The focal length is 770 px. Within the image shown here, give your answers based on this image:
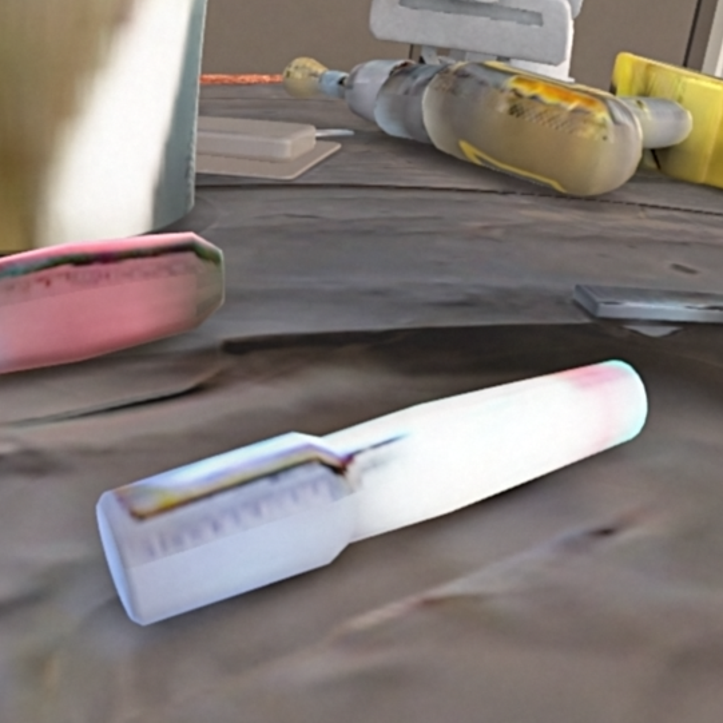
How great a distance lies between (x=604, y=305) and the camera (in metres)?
0.229

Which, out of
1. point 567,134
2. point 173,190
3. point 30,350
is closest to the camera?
point 30,350

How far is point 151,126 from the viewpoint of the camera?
25.0 cm

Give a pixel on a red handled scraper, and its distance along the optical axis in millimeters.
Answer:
[35,320], 165 millimeters

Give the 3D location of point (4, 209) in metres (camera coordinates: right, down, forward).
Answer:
(-0.121, -0.053, 0.239)

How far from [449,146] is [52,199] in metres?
0.247

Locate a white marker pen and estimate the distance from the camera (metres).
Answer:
[370, 487], 0.118 metres

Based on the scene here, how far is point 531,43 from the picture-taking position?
0.699 m

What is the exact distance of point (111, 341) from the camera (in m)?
0.177

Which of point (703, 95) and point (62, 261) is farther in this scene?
point (703, 95)

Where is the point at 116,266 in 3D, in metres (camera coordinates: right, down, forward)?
(-0.057, -0.023, 0.172)

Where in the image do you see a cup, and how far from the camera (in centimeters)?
(58,54), 22.0 centimeters

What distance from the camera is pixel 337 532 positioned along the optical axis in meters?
0.114

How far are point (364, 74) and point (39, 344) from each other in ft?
1.165

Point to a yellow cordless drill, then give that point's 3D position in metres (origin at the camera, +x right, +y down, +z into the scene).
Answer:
[495, 119], at (0.065, -0.127, 0.383)

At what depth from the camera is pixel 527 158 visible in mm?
377

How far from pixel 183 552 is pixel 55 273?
0.092 m

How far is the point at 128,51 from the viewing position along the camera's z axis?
231mm

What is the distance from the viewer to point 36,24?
0.214 m

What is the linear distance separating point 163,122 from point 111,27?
4.0cm

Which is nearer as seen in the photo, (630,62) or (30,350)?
(30,350)

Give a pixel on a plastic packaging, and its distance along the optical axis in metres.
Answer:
(294,154), 0.383 metres
